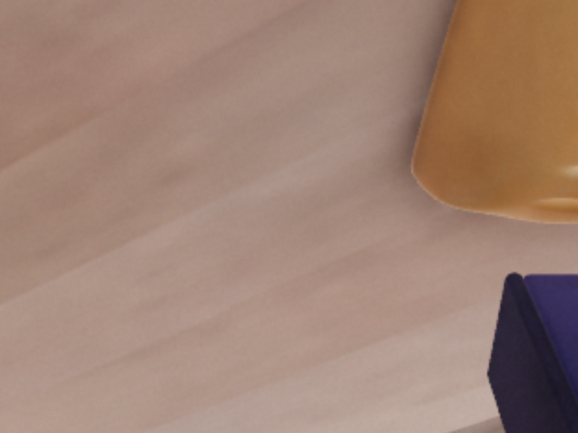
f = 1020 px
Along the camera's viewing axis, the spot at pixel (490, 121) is 8 inches out.
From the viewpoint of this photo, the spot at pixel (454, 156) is 8 inches away.
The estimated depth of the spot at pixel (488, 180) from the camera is 8 inches.
